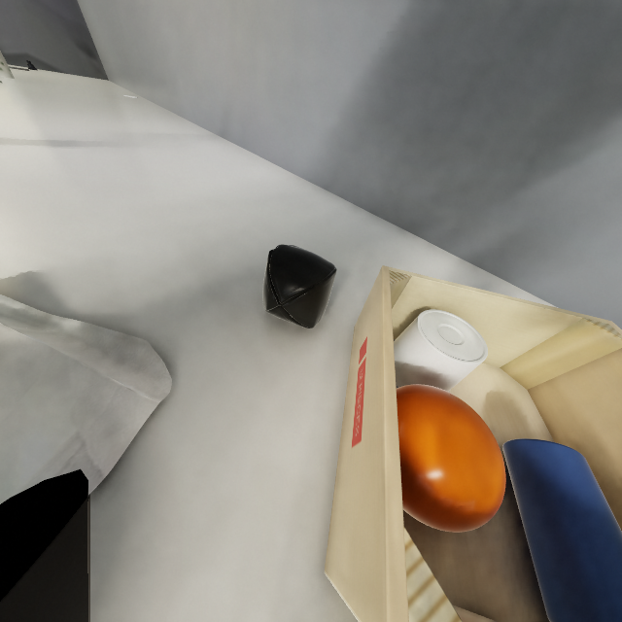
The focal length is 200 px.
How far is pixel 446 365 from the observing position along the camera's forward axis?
0.101 metres

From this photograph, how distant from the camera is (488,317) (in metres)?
0.127

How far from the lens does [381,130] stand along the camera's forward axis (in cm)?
29.9

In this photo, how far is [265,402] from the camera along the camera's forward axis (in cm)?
11.9

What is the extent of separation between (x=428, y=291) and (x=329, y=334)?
75 millimetres

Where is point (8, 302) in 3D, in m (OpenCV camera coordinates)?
(-0.199, -0.005, 0.132)

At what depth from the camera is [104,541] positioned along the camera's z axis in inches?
3.05

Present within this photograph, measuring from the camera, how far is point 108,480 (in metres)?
0.089

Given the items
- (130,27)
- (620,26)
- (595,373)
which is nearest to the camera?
(595,373)

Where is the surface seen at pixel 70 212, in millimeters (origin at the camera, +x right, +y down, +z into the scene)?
(-283, -116, 237)

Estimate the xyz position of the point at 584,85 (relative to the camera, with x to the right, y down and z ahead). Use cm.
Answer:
(22.9, -18.9, 16.8)

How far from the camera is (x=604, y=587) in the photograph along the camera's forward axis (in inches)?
2.56

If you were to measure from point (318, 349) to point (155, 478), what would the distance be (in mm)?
107

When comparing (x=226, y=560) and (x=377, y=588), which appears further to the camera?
(x=226, y=560)

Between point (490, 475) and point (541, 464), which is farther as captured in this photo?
point (541, 464)

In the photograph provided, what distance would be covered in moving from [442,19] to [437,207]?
182 mm

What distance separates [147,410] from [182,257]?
153 mm

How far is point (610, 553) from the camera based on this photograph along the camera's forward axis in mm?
69

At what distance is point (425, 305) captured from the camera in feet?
0.435

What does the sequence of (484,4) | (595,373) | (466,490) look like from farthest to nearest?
1. (484,4)
2. (595,373)
3. (466,490)

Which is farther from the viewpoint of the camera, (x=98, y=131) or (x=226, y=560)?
(x=98, y=131)

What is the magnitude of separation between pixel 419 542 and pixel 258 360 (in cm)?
11.7

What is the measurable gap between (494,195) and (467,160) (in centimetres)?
5.2
